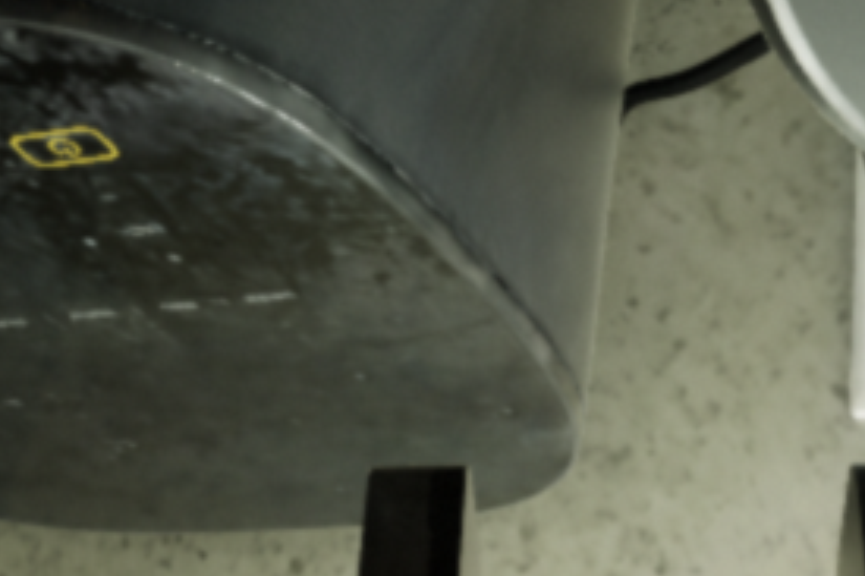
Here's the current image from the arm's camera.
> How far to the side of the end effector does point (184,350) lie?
Should be 11 cm left.
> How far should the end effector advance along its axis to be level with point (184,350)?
That'd be 24 cm.
